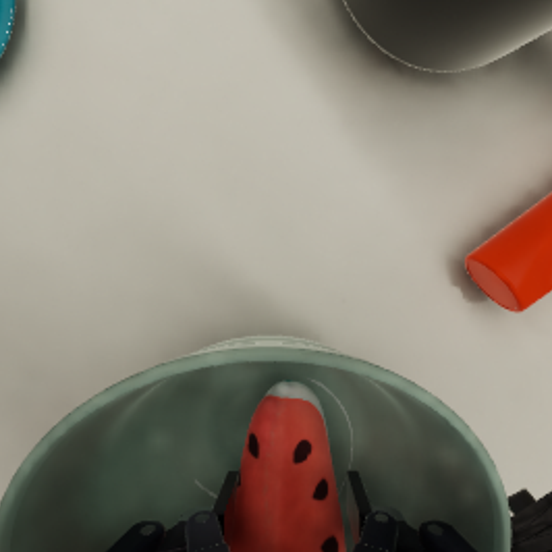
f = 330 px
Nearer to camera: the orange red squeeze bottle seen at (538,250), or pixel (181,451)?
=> orange red squeeze bottle seen at (538,250)
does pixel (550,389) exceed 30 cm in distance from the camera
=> no
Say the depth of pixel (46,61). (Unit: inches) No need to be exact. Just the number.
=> 6
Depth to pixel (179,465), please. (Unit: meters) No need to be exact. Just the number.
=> 0.18
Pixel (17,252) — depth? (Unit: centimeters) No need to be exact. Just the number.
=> 17
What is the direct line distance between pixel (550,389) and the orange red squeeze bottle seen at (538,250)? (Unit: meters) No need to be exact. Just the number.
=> 0.11
